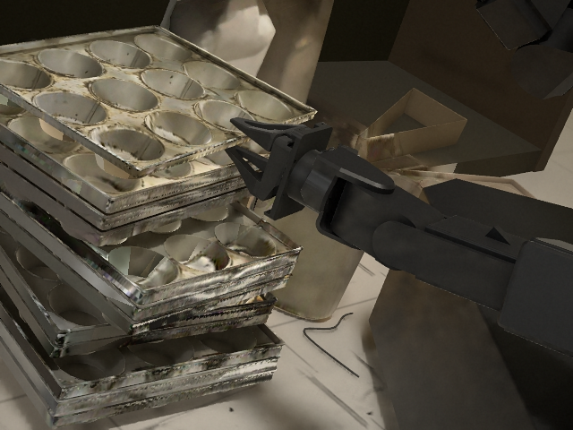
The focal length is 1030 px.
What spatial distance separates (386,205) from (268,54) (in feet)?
2.166

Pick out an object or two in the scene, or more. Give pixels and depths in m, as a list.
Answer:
- silver muffin tin (84, 80): 1.134 m

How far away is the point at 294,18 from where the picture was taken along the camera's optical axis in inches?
62.14

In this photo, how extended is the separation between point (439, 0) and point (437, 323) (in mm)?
1385

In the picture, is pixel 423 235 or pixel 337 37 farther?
pixel 337 37

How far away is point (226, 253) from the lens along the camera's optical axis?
1.119 m

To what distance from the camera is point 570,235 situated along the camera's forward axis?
1.323 m

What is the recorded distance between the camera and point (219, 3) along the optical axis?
146.4 centimetres

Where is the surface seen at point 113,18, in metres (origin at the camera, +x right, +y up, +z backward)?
(-0.310, 0.351, -1.834)

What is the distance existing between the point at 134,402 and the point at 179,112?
0.319 m

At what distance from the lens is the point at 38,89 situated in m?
1.077

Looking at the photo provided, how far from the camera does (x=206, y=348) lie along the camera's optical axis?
1.162 metres

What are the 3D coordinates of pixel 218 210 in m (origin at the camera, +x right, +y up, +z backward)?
(-0.081, 0.005, -1.223)

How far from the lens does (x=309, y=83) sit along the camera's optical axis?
1670 millimetres

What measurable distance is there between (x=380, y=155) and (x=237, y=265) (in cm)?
84.1

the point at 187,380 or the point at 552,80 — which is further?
the point at 552,80

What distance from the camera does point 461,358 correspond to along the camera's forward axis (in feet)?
3.523

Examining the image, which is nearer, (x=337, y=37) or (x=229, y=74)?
(x=229, y=74)
